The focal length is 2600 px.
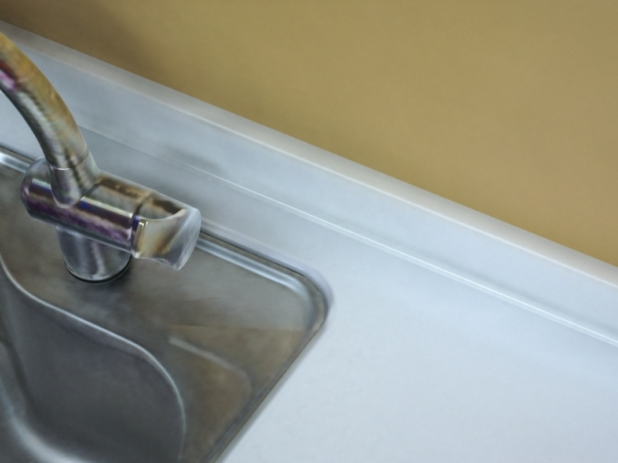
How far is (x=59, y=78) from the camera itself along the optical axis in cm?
200.1

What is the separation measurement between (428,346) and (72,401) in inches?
12.56

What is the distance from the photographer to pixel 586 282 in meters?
1.797

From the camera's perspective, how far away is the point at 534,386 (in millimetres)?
1805

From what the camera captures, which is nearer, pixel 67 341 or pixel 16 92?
pixel 16 92

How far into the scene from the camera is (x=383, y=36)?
5.761 feet

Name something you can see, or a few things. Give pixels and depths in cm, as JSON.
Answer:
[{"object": "silver faucet", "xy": [84, 204], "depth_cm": 186.1}, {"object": "faucet lever handle", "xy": [178, 226], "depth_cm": 181.3}]

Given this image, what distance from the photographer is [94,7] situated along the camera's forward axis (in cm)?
193.2

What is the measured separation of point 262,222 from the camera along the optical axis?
1.933 m

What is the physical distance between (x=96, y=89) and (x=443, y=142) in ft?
1.038

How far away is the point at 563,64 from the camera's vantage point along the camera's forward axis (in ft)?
5.476

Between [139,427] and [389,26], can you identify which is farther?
[139,427]

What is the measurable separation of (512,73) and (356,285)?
0.249m

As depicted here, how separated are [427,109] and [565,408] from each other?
0.744 ft

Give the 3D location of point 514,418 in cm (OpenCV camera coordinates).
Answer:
(14.1, 12.9, 178.8)

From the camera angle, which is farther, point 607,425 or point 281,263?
point 281,263

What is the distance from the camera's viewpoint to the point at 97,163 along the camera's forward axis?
199.1 cm

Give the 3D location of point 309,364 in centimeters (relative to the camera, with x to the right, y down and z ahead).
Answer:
(0.0, 9.4, 183.9)
